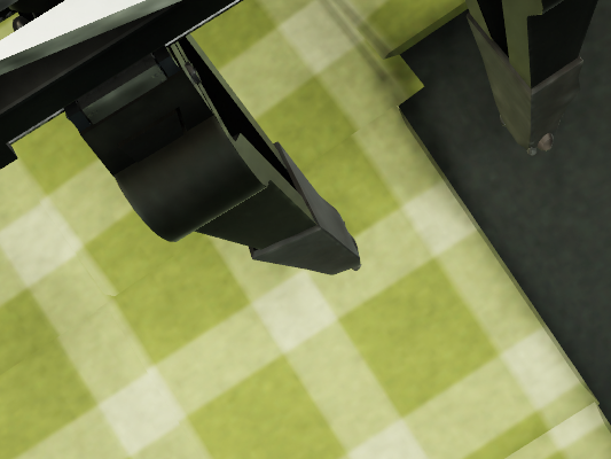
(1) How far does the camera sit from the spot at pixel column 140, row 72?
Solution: About 28.2 cm.
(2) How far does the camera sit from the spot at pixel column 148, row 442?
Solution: About 39.5 cm.
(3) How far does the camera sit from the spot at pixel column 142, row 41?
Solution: About 27.8 cm.
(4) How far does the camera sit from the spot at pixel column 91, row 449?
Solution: About 39.5 cm.
